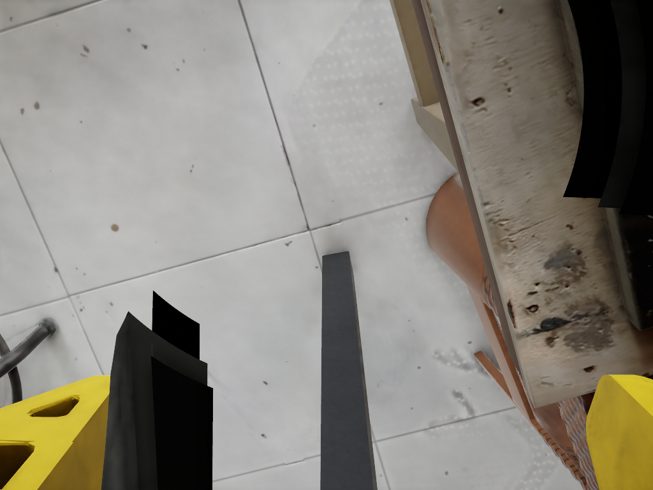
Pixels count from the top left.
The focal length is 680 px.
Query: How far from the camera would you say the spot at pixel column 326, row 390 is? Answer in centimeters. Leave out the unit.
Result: 67.7
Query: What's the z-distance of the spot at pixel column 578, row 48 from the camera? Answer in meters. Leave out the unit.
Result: 0.305
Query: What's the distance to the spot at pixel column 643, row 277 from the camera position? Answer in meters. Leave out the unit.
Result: 0.339
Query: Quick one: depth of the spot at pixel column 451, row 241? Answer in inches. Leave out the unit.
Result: 36.7
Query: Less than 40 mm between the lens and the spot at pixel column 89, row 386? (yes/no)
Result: No
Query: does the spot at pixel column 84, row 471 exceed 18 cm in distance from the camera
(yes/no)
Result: No
